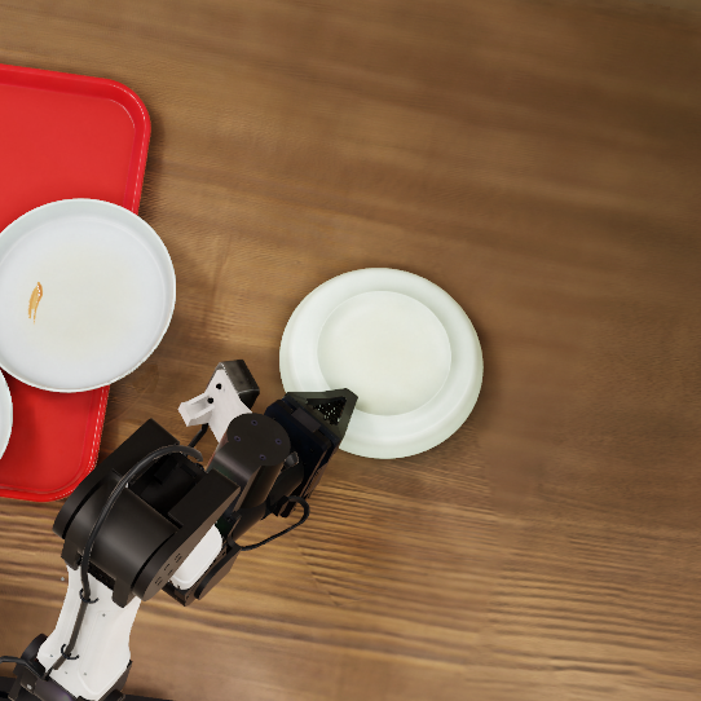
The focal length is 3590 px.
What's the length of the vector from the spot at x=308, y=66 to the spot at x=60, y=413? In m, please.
0.41 meters
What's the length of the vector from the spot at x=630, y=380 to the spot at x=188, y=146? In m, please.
0.46 meters
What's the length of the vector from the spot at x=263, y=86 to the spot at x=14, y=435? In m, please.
0.41 meters
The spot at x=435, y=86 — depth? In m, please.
3.33 meters
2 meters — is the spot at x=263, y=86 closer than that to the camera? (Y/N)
N
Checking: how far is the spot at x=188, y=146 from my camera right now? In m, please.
3.31 meters
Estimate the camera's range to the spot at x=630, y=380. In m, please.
3.25 meters
